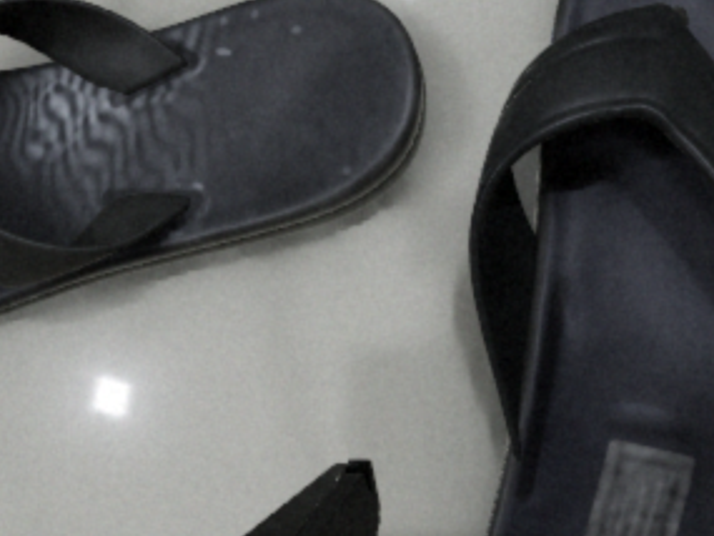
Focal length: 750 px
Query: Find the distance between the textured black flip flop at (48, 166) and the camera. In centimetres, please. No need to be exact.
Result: 25 centimetres.
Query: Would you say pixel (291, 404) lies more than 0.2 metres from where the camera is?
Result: Yes.
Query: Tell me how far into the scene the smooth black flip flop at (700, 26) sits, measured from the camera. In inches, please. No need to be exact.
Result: 8 inches.
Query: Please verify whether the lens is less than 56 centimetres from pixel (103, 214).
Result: Yes.
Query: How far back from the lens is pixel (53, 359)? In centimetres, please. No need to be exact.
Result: 26 centimetres.
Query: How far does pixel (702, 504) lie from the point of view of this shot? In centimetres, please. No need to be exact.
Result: 19 centimetres.
